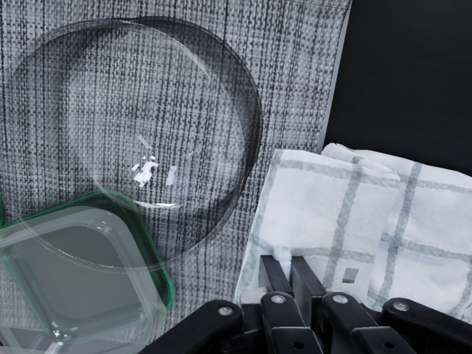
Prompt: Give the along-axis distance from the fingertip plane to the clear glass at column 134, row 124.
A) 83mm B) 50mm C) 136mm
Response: B)

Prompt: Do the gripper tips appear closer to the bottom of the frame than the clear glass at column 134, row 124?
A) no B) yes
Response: B)

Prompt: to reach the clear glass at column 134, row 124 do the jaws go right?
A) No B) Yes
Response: A)

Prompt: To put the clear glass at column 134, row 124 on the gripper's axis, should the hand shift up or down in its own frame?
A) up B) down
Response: A)

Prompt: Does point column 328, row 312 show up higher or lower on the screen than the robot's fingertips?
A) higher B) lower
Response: B)

